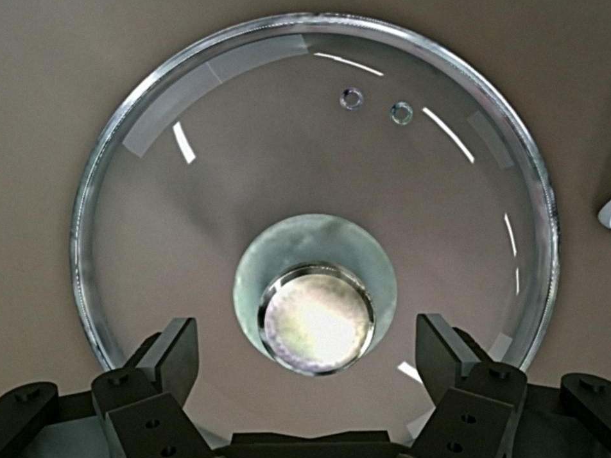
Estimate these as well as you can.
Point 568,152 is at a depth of 21.1cm.
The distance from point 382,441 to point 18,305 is 22.2cm.
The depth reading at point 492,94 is 19.1cm.
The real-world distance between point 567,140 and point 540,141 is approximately 1.3cm.
